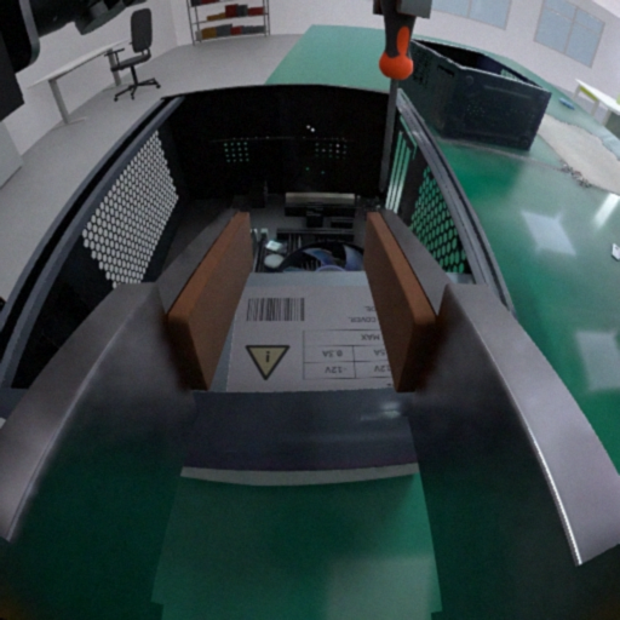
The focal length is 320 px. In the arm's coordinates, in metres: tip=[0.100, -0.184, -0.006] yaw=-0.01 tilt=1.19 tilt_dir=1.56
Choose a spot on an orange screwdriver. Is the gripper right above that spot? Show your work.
Orange screwdriver: at (392, 67)
Spot straight below the gripper: (308, 342)
Offset right in the image ≈ 0.042 m
Offset up in the image ≈ 0.117 m
Image right, in the arm's axes = (cos(yaw), sin(yaw)) = (cos(-0.01), sin(-0.01)) = (1.000, -0.010)
Image up, in the arm's axes = (-sin(yaw), cos(yaw)) = (0.010, 1.000)
Move = offset right × image right + offset up × image up = 0.042 × (1.000, -0.010) + 0.117 × (0.010, 1.000) = (0.043, 0.117) m
Goal = tip + move = (0.100, -0.184) + (0.043, 0.117) = (0.143, -0.067) m
Length of the move = √(0.043² + 0.117²) = 0.125 m
Lined up (within 0.02 m)? 0.125 ≥ 0.02, so no
